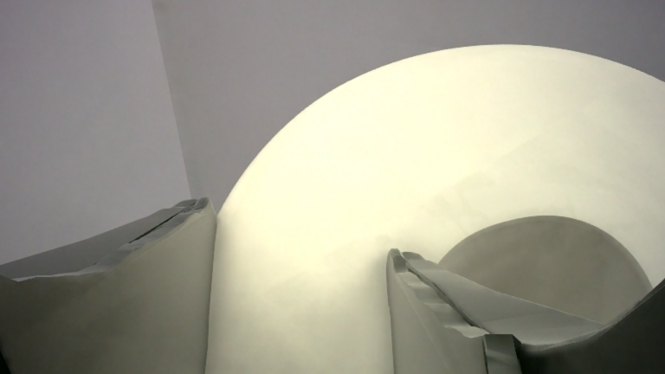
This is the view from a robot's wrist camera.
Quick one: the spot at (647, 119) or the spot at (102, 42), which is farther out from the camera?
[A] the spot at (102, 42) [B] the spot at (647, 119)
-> A
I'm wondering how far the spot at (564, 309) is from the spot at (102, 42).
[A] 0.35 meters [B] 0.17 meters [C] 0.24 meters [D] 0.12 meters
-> A
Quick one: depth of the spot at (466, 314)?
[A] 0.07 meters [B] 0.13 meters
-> A
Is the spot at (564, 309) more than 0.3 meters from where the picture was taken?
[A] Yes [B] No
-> B
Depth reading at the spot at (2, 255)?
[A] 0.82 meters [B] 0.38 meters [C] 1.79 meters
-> B
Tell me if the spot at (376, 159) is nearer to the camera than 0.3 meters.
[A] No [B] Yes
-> B
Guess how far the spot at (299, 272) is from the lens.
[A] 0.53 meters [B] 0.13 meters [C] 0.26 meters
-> B
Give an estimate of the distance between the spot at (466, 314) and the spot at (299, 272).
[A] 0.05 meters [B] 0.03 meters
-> A
